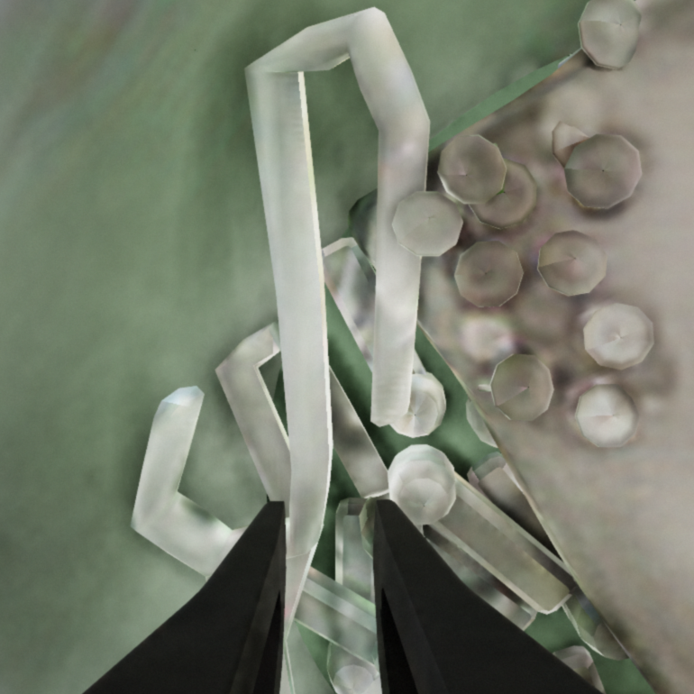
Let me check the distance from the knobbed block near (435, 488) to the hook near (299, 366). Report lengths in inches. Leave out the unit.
1.5

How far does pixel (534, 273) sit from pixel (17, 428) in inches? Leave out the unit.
3.3

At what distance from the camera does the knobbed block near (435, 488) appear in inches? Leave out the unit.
4.9

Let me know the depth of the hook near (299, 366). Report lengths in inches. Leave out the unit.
4.4

